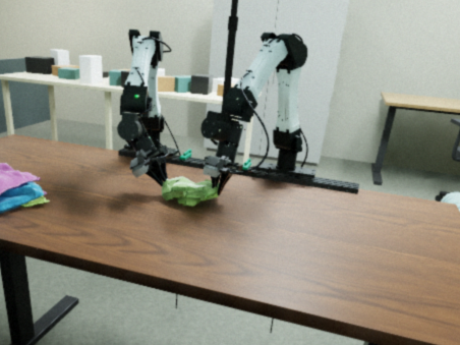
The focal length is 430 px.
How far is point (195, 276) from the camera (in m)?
0.884
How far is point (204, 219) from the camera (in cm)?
114.8
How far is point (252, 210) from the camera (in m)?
1.227
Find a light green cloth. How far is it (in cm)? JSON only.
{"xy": [202, 189], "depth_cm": 121.0}
